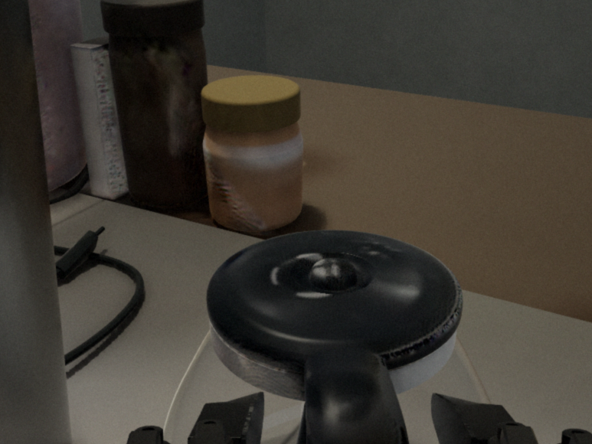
- How deep is the black power cord near (80, 250) relative to the fingertips, in the gripper's pointing direction?
Options: 33.2 cm | 21.7 cm
- 33.2 cm
- How far apart are the jaw tips and the yellow-lidded jar near (274, 161)?
Options: 7.6 cm | 39.6 cm | 22.9 cm | 13.2 cm
- 39.6 cm
- What translation, sideways and vertical only, points the jaws at the black power cord near (80, 250)?
Options: left: 18.5 cm, then up: 1.4 cm | right: 18.5 cm, then up: 1.4 cm
- left: 18.5 cm, then up: 1.4 cm
- Determine if the end effector, advanced 13 cm along its pointing direction, would still be short of the surface at (32, 102).
Options: No | Yes
- No
